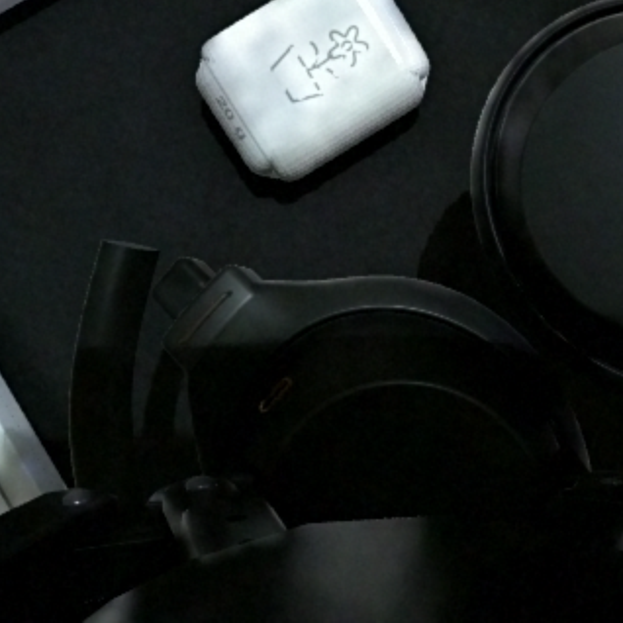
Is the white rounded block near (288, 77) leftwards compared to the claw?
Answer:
Yes.
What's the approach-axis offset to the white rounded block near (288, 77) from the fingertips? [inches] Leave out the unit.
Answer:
2.0
